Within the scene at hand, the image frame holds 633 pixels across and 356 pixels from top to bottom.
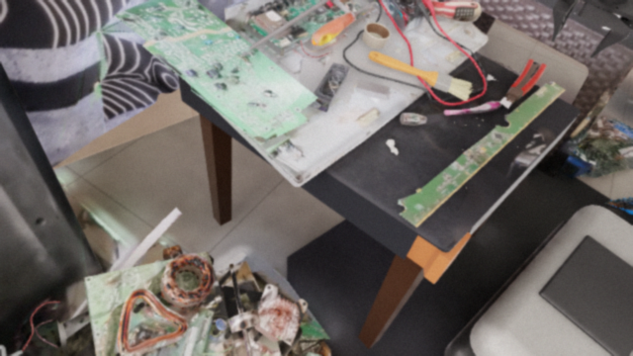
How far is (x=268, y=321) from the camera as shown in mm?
645

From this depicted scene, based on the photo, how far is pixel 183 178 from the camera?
1038 millimetres

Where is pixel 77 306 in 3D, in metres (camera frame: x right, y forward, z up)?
(-0.430, 0.746, -0.230)

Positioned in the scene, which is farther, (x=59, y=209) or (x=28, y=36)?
(x=59, y=209)

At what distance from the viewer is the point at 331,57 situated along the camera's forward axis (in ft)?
2.18

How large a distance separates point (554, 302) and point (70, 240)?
811mm

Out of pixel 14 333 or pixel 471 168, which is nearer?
pixel 471 168

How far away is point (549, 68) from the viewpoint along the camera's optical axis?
1.65 m

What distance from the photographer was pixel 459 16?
0.79 metres

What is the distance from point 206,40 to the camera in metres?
0.57

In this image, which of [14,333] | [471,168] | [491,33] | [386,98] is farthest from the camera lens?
[491,33]

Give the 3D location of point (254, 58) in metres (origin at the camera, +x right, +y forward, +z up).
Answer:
(-0.085, 0.571, 0.164)

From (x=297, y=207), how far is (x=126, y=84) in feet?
1.59

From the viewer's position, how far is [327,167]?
0.56m

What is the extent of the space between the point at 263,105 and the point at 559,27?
474mm

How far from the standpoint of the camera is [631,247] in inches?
31.64

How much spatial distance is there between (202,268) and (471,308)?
0.60 meters
